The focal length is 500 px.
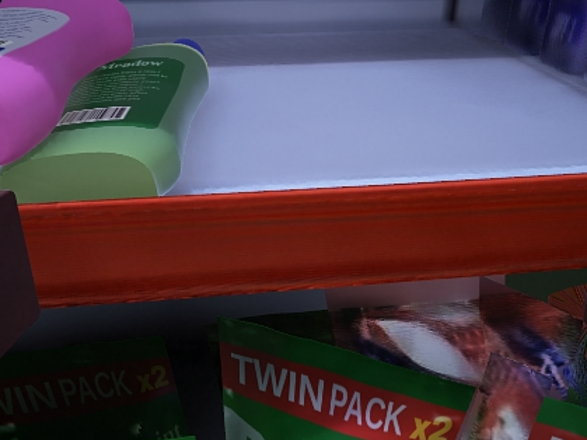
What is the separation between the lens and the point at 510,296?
359mm

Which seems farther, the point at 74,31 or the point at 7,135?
the point at 74,31

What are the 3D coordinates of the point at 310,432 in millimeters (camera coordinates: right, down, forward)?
(11, 139, 333)

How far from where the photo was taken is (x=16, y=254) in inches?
2.94

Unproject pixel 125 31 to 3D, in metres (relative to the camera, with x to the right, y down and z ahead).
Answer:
(-0.108, -0.121, 0.325)

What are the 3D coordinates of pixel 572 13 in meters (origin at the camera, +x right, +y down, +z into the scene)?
(0.246, -0.182, 0.433)

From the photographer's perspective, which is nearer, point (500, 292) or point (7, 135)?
point (7, 135)

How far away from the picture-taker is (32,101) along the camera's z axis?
0.689ft

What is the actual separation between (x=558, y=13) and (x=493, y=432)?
1.209 ft

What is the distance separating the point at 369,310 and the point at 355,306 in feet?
0.04

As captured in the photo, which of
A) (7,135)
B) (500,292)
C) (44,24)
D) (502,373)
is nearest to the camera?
(7,135)

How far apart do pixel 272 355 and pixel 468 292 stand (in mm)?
150

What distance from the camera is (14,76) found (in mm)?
207

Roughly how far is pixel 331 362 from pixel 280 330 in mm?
105

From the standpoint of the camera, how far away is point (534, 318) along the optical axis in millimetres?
365

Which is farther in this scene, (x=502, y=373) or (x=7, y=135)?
(x=502, y=373)

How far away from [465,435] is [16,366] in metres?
0.30

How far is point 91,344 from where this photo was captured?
1.096 ft

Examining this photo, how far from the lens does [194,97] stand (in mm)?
318

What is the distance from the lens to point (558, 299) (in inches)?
18.51

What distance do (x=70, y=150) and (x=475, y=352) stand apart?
1.059 ft

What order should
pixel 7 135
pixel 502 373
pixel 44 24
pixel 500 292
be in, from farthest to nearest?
pixel 500 292
pixel 502 373
pixel 44 24
pixel 7 135

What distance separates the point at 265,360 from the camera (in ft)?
1.09
